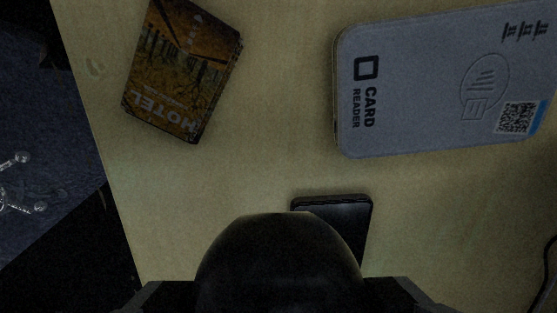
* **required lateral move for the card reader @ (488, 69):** Right.
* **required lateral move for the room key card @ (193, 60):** Left.
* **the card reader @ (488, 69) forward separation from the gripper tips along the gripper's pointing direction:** 5.2 centimeters.
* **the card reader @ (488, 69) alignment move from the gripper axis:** 12.3 centimeters to the right; 10.0 centimeters up.
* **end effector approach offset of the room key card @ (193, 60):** 6.9 centimeters.
